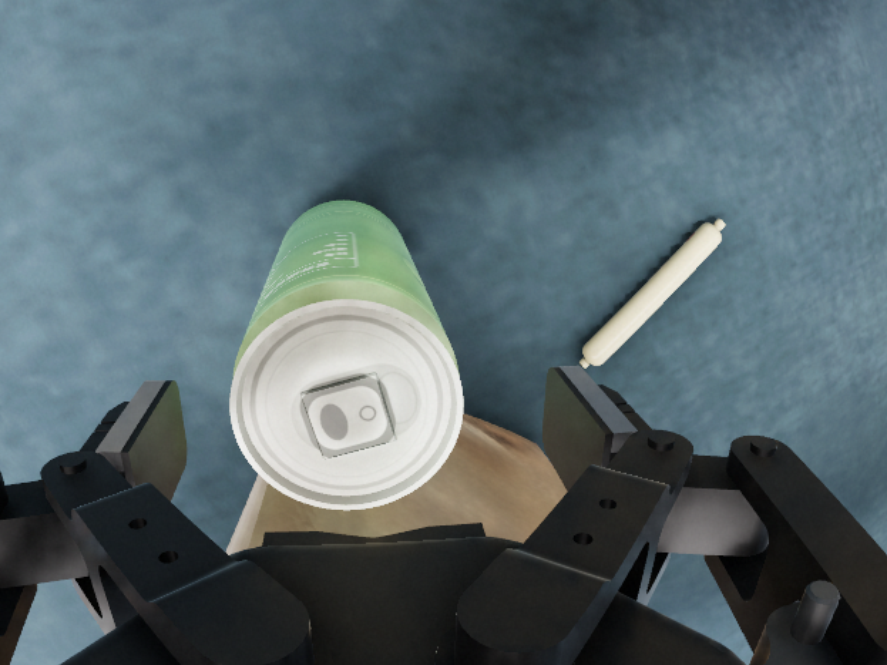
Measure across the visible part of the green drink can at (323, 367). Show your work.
Actual span: about 5.3 cm
Edge pixels: (229, 410), (437, 316)
Span in pixels = sqrt((437 - 229)^2 + (410 - 316)^2) = 228 px
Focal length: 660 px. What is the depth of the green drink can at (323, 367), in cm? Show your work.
Depth = focal length * actual span / span in pixels = 660 * 5.3 / 228 = 15.3 cm
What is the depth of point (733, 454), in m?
0.100
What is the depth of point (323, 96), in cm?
26.2
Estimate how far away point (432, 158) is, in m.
0.273
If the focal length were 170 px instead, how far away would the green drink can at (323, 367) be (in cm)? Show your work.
Depth = focal length * actual span / span in pixels = 170 * 5.3 / 228 = 4.0 cm
